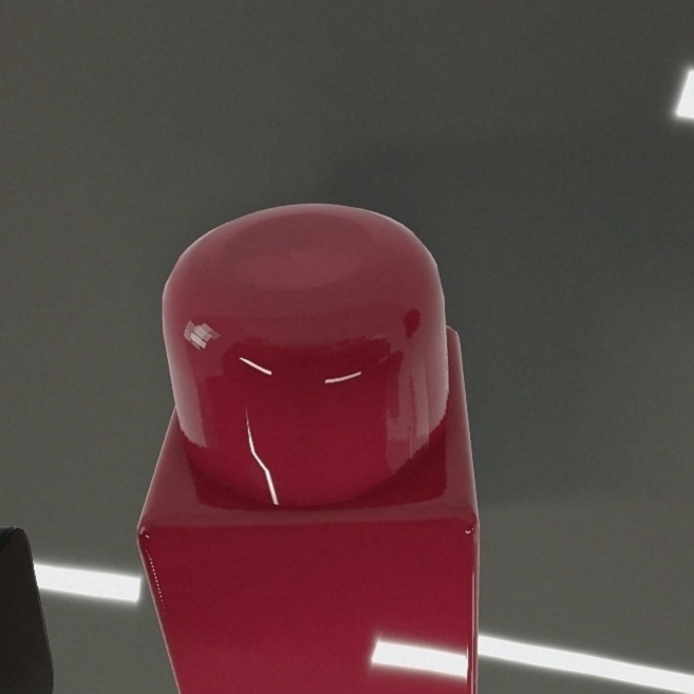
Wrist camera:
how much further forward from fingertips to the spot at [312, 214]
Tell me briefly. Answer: Approximately 0.9 cm.
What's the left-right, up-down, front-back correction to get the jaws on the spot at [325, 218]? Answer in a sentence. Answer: Shift 0.9 cm to the left, 3.3 cm up and 0.8 cm forward.
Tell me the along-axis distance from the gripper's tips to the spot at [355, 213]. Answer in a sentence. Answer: I'd say 0.9 cm.
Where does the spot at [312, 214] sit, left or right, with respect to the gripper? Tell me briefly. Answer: My answer: left.
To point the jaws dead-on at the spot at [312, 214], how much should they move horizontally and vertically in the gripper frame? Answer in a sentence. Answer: In the tool frame, pointing the fingers straight at the spot at [312, 214] calls for a shift of 1.0 cm to the left and 3.3 cm up.
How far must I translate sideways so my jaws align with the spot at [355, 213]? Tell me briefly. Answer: 0.6 cm to the left or so.
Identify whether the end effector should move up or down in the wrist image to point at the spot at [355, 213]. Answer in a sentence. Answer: That's a move up.
